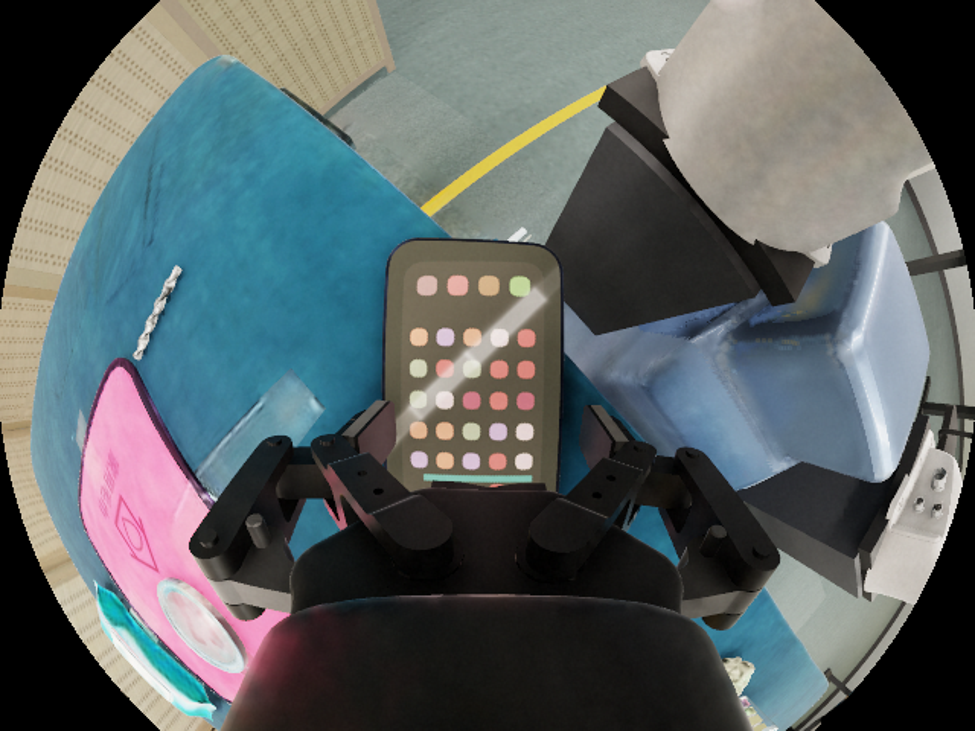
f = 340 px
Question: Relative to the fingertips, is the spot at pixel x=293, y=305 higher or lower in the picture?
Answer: In the picture, the spot at pixel x=293, y=305 appears higher than the fingertips.

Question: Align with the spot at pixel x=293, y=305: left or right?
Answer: I'm going with left.

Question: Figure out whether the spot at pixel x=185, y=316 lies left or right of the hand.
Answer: Hmm, left.

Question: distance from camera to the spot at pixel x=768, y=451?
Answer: Looks like 31.7 centimetres.

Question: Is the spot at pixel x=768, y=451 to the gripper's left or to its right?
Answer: Right, that's it.

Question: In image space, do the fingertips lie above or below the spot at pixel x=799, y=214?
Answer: In the frame, the fingertips are below the spot at pixel x=799, y=214.

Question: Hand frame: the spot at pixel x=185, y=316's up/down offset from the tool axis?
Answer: Moving 5.3 centimetres up aligns it.

